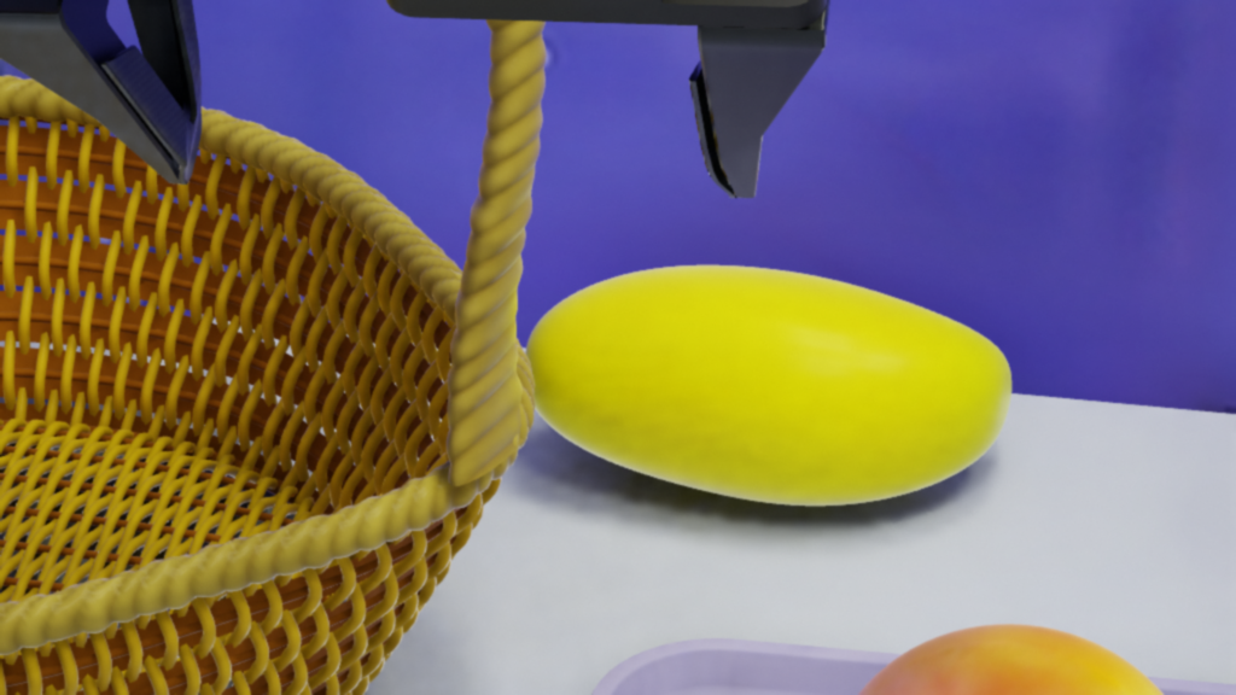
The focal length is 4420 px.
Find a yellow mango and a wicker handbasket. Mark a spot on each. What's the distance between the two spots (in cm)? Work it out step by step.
Yellow mango: at (733, 413), depth ≈ 102.8 cm
Wicker handbasket: at (328, 556), depth ≈ 89.8 cm
Difference across the image ≈ 9.0 cm
Depth difference = 102.8 - 89.8 = 13.0 cm
Distance = √(difference across the image² + depth difference²) = √(9.0² + 13.0²) = 15.8 cm
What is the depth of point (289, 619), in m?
0.909
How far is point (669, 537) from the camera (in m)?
1.049
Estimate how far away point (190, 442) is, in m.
1.074
